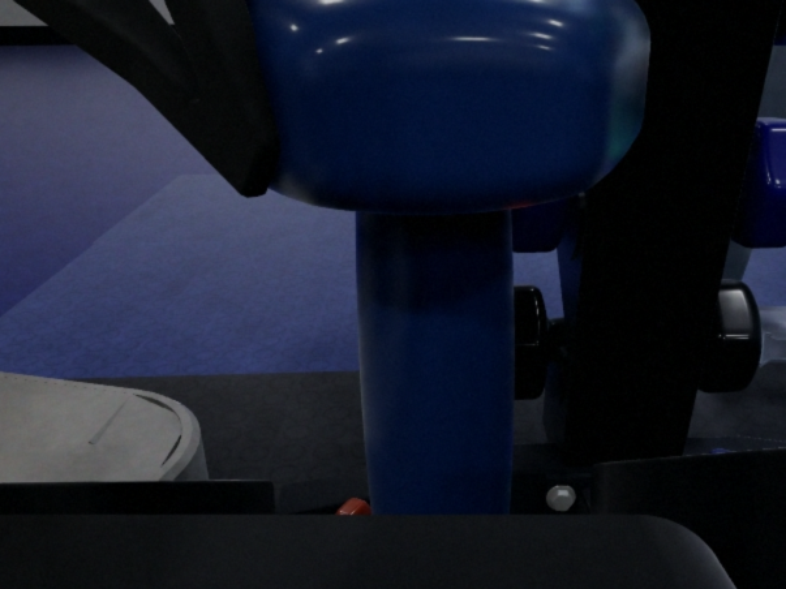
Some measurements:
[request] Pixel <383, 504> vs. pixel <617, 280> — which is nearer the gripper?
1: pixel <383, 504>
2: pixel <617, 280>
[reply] 1: pixel <383, 504>
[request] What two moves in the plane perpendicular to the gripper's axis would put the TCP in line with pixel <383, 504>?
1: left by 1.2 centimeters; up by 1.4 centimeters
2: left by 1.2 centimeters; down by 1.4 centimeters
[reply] 2: left by 1.2 centimeters; down by 1.4 centimeters
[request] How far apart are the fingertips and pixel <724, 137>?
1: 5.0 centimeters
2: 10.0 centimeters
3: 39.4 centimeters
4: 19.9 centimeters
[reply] 3: 39.4 centimeters
